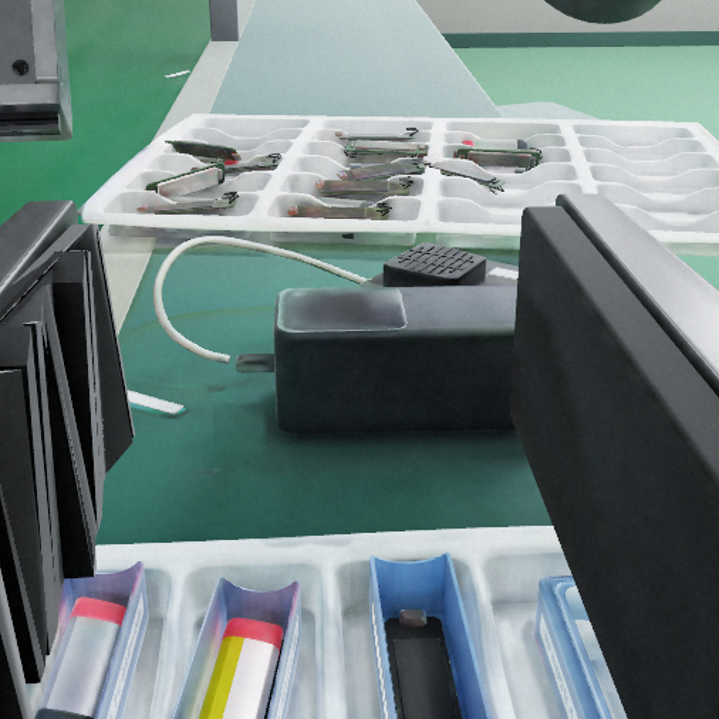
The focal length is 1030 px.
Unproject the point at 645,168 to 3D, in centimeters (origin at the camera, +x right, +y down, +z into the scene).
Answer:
(23.0, -15.3, 82.8)

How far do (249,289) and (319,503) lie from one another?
9.16 inches

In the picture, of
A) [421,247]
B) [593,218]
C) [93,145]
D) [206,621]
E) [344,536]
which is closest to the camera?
[593,218]

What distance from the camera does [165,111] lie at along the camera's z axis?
3.842 feet

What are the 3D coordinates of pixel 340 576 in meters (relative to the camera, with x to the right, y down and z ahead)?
(-0.006, 0.072, 0.343)

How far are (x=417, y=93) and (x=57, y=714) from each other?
0.95 metres

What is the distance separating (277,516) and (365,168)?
0.43 m

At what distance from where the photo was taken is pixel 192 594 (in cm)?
34.1

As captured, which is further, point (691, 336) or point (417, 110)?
point (417, 110)

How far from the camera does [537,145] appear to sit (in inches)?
34.51

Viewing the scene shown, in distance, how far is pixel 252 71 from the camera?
1255 millimetres

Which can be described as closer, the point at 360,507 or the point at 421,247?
the point at 360,507

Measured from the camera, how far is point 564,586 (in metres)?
0.33

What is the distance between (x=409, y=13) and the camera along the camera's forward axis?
173.7 centimetres

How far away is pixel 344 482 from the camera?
0.43 m

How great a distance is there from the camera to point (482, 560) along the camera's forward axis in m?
0.34

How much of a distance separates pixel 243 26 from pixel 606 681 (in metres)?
1.45
